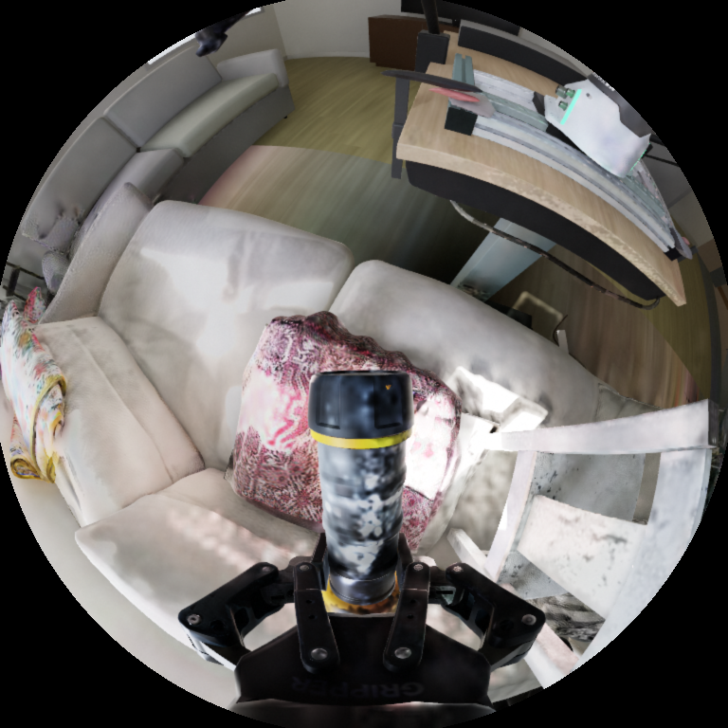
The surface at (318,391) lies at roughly 10.7 centimeters from the camera.
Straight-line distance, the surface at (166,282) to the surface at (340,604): 87.5 centimeters.
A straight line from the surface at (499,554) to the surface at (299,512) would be 34.7 centimeters long.
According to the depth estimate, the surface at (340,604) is 10.6 centimeters from the camera.
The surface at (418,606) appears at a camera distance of 6.4 centimeters.
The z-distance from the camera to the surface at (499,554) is 26.4 centimeters.
